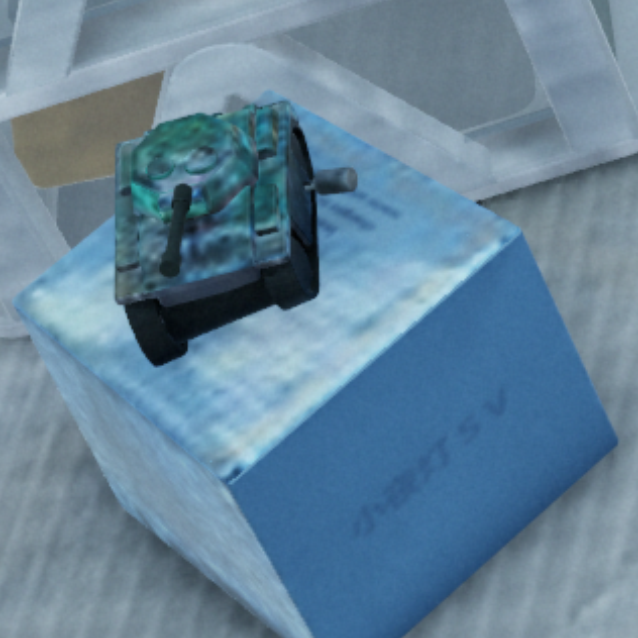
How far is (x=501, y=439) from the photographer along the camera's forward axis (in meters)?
0.702

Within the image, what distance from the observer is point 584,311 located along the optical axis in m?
0.753

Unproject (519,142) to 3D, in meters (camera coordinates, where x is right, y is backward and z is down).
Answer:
(0.043, -0.786, -0.038)

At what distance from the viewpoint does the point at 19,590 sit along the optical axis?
2.482ft

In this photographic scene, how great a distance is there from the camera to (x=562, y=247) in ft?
2.521

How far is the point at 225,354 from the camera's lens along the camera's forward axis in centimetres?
68.8

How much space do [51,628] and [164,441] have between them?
0.076 meters

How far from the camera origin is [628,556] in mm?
702

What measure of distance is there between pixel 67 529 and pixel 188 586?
0.037m

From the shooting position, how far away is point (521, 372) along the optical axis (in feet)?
2.290

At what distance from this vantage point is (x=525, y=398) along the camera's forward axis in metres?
0.701

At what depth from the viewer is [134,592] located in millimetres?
744

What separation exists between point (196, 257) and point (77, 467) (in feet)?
0.372

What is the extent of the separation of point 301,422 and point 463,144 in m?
0.131

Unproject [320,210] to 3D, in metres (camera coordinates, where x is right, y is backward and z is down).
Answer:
(0.000, -0.706, -0.021)

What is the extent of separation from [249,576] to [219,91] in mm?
113

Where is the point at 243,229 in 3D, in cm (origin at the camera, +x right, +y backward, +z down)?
(-1.4, -67.4, -1.6)
